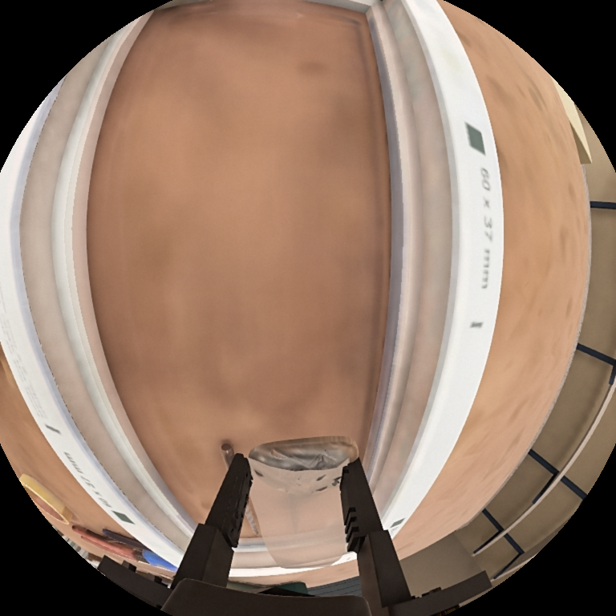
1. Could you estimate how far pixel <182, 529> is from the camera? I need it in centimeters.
about 11.4 cm
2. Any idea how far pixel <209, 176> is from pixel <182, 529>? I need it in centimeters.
about 26.1 cm
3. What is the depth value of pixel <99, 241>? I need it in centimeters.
about 7.6 cm
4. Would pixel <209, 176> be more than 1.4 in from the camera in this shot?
yes
